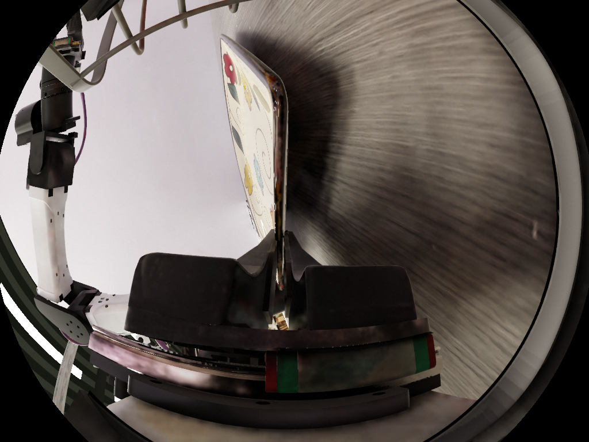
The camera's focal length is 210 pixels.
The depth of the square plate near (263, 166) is 0.150m.
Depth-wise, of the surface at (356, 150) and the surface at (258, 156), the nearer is the surface at (356, 150).
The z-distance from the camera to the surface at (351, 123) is 0.071m.
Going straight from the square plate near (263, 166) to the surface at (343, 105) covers 0.090m.
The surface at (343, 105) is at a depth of 0.071m.
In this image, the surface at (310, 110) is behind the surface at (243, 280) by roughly 0.052m.
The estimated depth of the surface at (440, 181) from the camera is 0.045m.
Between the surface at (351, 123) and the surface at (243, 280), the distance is 0.066m.
